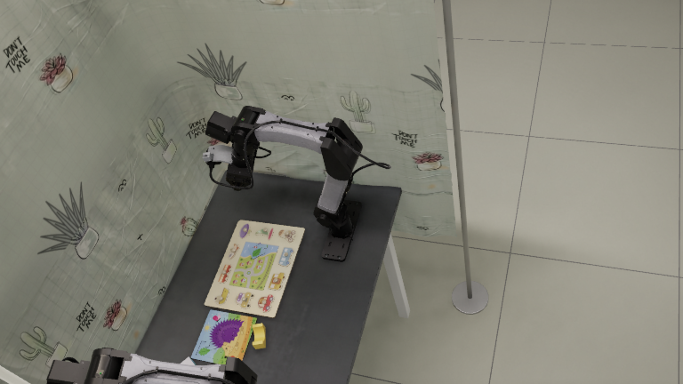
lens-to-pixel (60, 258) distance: 1.48 m
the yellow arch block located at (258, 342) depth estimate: 1.70 m
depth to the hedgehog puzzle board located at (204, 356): 1.74 m
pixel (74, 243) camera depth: 1.51 m
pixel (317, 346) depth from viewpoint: 1.69 m
